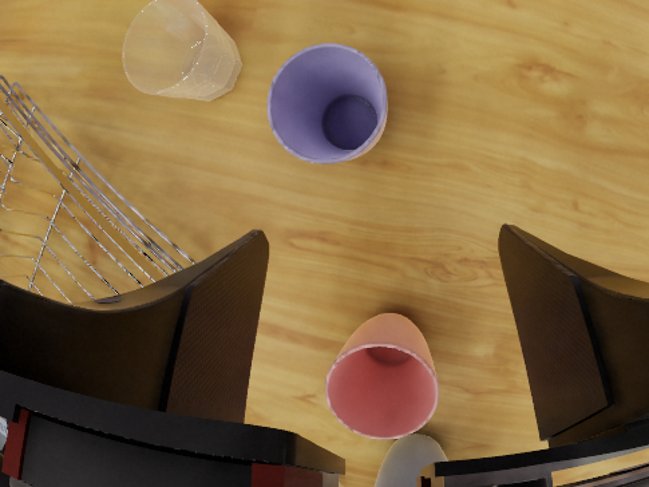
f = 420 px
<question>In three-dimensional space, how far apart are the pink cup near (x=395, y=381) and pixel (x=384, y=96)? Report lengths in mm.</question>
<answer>239 mm</answer>
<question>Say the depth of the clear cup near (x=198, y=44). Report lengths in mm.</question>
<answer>Approximately 369 mm.</answer>
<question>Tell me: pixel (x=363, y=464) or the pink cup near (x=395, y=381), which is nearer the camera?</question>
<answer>It looks like the pink cup near (x=395, y=381) is nearer.</answer>
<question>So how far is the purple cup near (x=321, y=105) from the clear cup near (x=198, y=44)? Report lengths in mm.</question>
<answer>I'd say 144 mm.</answer>
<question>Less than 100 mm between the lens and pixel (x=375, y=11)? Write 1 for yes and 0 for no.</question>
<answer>0</answer>
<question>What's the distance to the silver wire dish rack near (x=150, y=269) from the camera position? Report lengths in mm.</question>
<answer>Around 302 mm.</answer>
